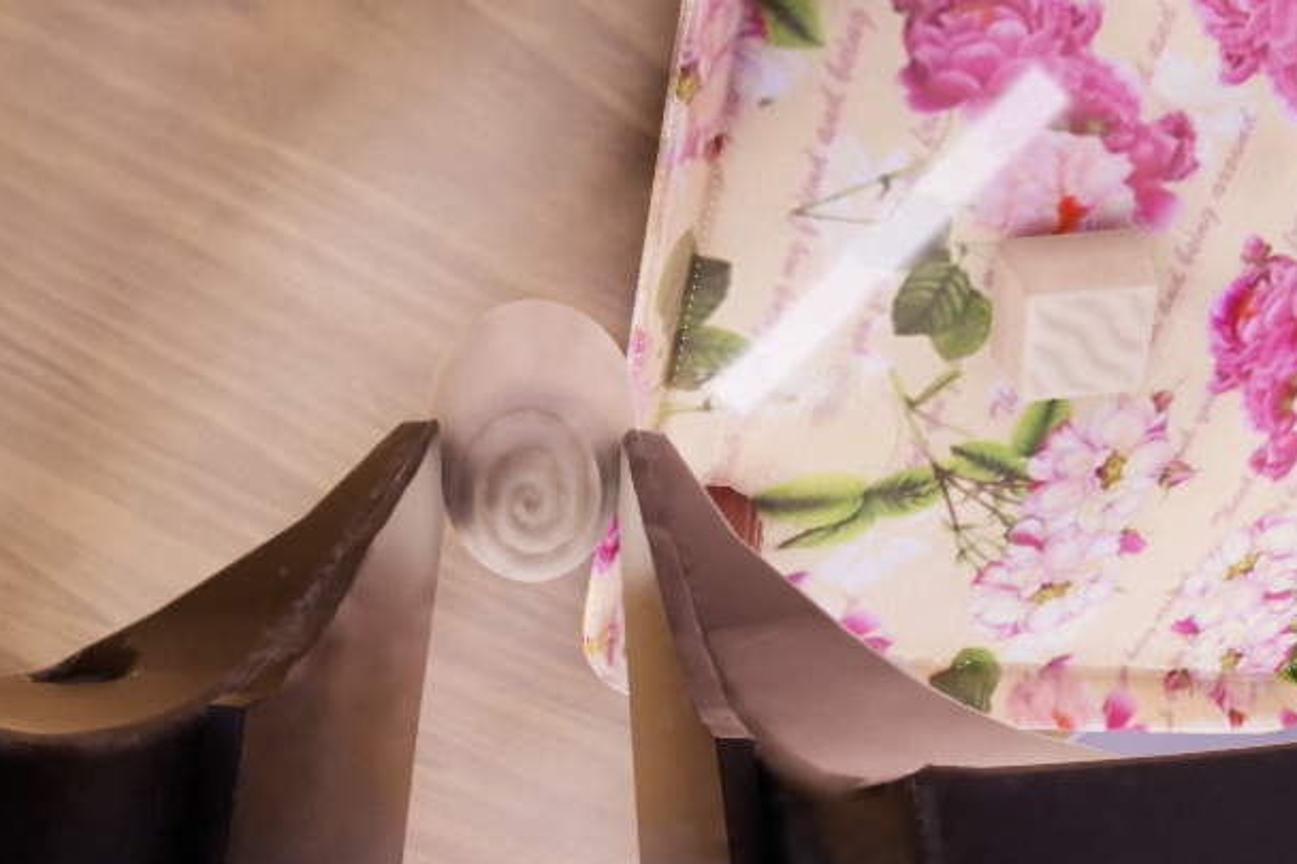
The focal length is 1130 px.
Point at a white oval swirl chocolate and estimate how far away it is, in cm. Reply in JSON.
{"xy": [527, 421], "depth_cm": 13.3}
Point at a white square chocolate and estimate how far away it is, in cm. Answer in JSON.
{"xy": [1089, 293], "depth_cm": 17.8}
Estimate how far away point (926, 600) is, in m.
0.250
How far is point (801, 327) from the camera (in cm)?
20.4
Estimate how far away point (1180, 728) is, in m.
0.264
